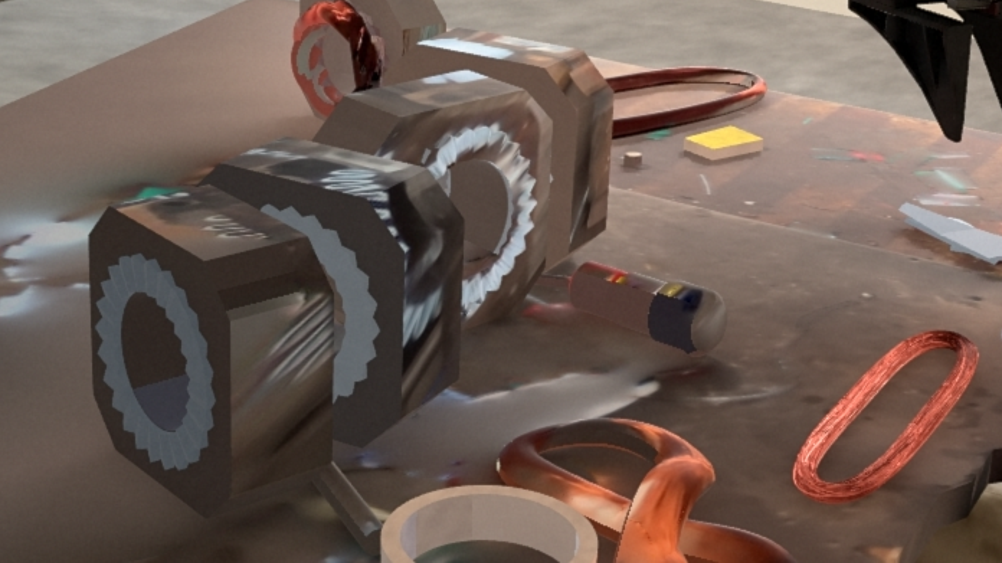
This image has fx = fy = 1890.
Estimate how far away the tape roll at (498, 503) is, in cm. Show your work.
True span ~ 9.1 cm
Edge pixels: (384, 524), (590, 524)
Span in the image = 590 - 384 = 206 px
Distance = focal length * true span / span in the image = 1890 * 9.1 / 206 = 83.5 cm
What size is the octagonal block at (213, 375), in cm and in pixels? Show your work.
True span ~ 15.9 cm
Edge pixels: (208, 184), (218, 515)
Span in the image = sqrt((218 - 208)**2 + (515 - 184)**2) = 331 px
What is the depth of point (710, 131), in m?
1.445
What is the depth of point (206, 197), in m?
0.908
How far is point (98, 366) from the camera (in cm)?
93.1
